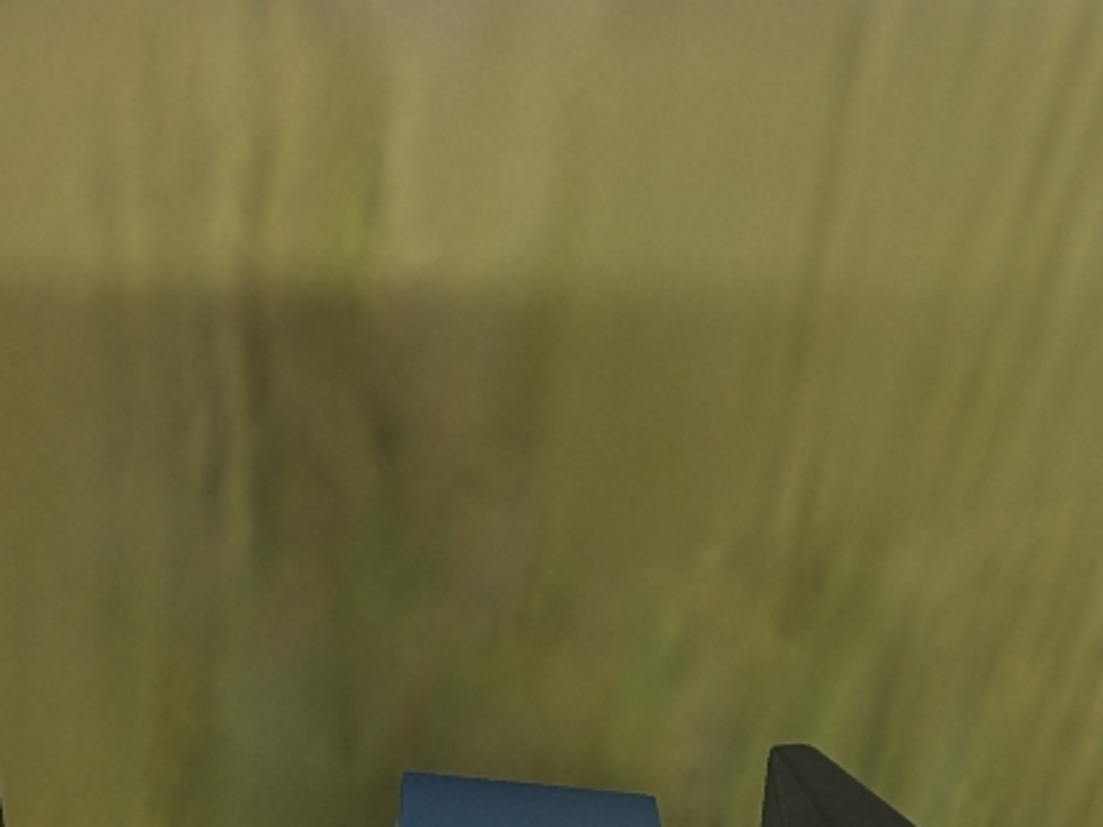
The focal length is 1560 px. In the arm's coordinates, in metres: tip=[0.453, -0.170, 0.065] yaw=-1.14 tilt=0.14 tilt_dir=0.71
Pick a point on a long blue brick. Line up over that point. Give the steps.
Long blue brick: pixel (481, 810)
Spot straight below the gripper: (415, 442)
Gap right in the image ≈ 0.008 m
Gap up in the image ≈ -0.044 m
Image right, in the arm's axes = (cos(yaw), sin(yaw)) = (cos(-1.14), sin(-1.14)) = (0.418, -0.909)
Image up, in the arm's axes = (-sin(yaw), cos(yaw)) = (0.909, 0.418)
Move = gap right × image right + gap up × image up = 0.008 × (0.418, -0.909) + (-0.044) × (0.909, 0.418) = (-0.037, -0.026) m
New position = tip + move = (0.453, -0.170) + (-0.037, -0.026) = (0.416, -0.196) m
Distance to move = √((-0.037)² + (-0.026)²) = 0.045 m
Lined up before moving (within 0.02 m)? 0.045 ≥ 0.02, so no
